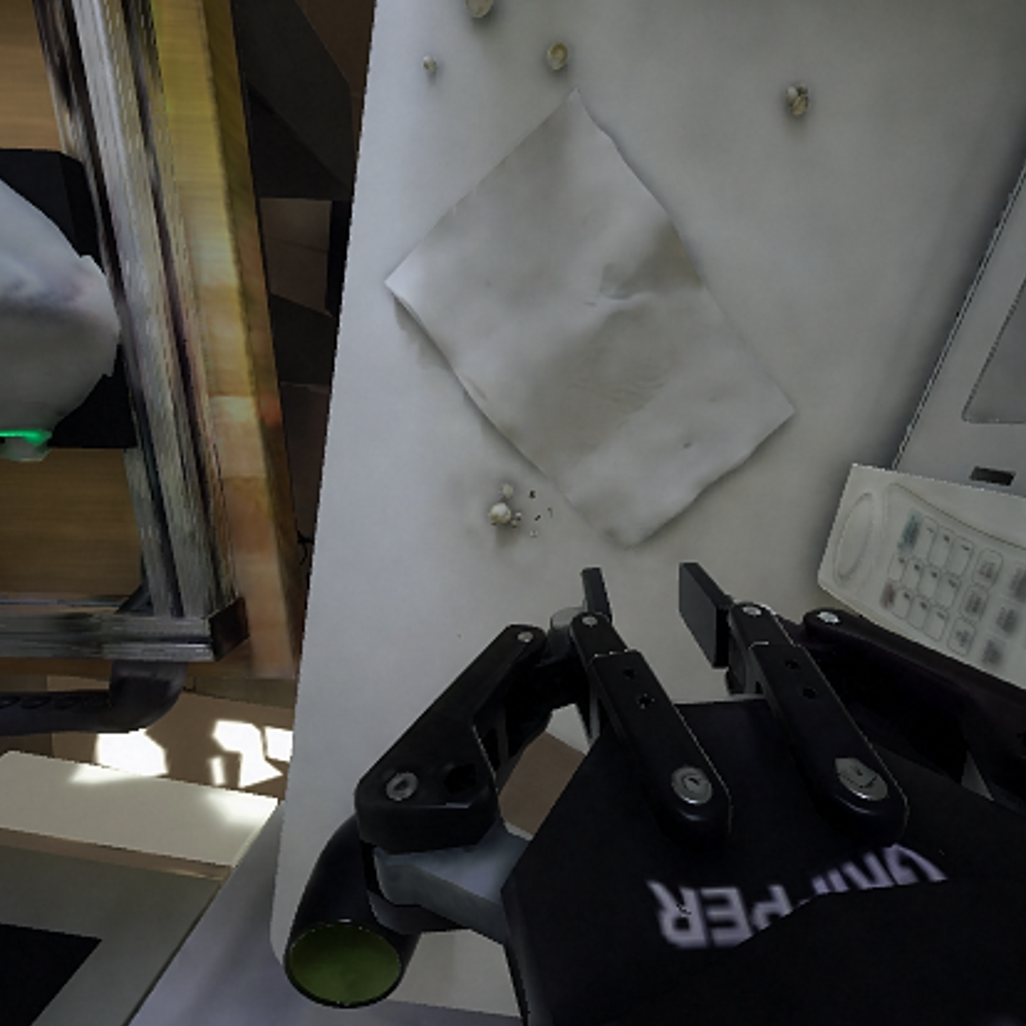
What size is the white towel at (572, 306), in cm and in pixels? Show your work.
Real size ≈ 27.4 cm
Endpoints: (478, 182), (707, 485)
Size in the image = √((707 - 478)² + (485 - 182)²) = 380 px
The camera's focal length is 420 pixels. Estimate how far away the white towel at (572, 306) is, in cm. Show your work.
Depth = focal length · real size / size in the image = 420 · 27.4 / 380 = 30.3 cm
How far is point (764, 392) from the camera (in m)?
0.326
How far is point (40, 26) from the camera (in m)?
0.237
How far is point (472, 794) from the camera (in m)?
0.069
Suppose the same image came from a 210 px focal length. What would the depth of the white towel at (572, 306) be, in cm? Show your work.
Depth = focal length · real size / size in the image = 210 · 27.4 / 380 = 15.1 cm
